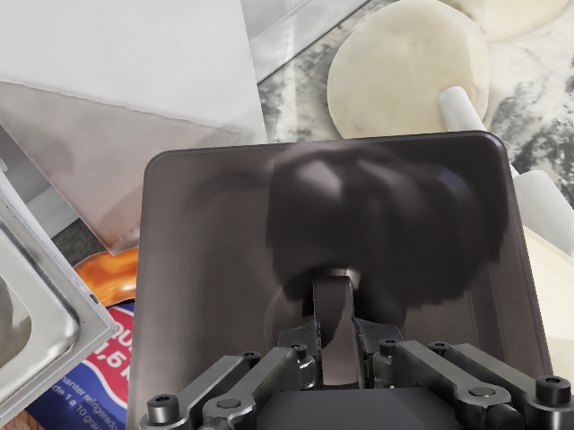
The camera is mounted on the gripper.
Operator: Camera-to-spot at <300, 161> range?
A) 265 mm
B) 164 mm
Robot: A
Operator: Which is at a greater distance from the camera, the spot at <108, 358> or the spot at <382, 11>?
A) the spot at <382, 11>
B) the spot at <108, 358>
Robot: A
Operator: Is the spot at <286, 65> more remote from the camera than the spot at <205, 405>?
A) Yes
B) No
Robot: A
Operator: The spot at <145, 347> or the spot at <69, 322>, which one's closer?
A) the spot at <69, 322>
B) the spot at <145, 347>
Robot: B
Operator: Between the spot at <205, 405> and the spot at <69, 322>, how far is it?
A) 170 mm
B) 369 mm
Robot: A
